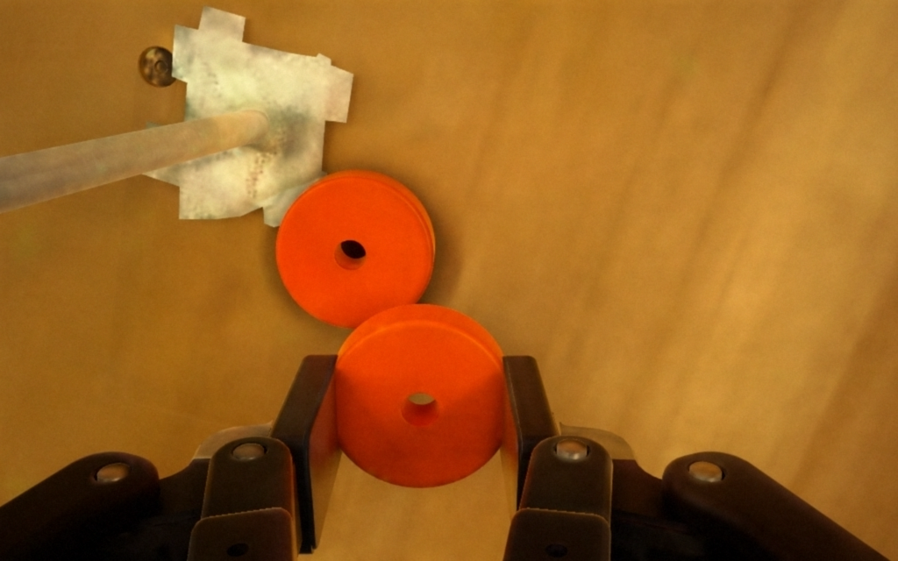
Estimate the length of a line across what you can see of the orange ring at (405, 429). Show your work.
Actual size ≈ 3.8 cm
Edge pixels: (419, 304), (419, 488)
Size in the image = 488 − 304 = 184 px
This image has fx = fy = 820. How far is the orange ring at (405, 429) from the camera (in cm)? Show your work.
Distance = focal length × actual size ÷ size in the image = 820 × 3.8 ÷ 184 = 16.9 cm
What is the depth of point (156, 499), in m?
0.118
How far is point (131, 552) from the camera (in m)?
0.115
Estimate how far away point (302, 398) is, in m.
0.144
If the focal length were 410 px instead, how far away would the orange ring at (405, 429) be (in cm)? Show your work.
Distance = focal length × actual size ÷ size in the image = 410 × 3.8 ÷ 184 = 8.5 cm
